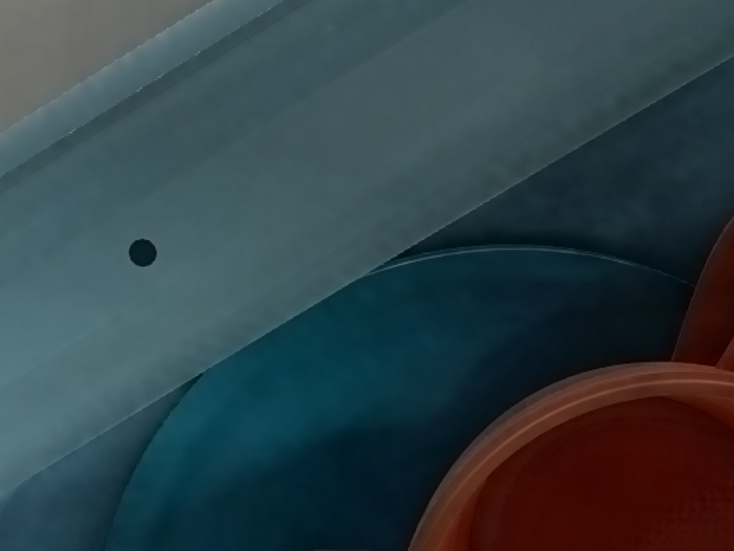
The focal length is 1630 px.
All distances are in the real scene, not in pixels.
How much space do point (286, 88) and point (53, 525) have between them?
85mm

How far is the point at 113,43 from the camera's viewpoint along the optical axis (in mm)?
241

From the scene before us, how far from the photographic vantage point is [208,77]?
0.144m

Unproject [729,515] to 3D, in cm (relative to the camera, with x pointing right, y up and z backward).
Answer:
(4.5, -3.0, -20.0)

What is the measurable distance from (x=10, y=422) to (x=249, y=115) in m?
0.035

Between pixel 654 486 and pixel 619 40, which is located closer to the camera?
pixel 619 40

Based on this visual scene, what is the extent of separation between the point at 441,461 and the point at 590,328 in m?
0.025

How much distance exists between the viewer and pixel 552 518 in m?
0.201

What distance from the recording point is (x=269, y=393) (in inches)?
7.75

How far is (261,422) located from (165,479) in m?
0.013

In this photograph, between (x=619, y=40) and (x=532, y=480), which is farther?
(x=532, y=480)

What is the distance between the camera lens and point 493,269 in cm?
19.1

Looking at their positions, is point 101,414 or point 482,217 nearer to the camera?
point 101,414

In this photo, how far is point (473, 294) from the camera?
19.4 cm

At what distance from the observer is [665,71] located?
141 mm

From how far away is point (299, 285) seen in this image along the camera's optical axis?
0.475ft

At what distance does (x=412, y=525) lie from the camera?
202 millimetres

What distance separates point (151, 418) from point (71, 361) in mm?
57

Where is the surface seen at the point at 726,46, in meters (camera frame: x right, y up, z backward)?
(0.031, 0.020, -0.141)

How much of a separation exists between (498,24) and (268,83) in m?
0.021

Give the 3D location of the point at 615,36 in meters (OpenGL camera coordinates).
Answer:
(0.021, 0.021, -0.140)
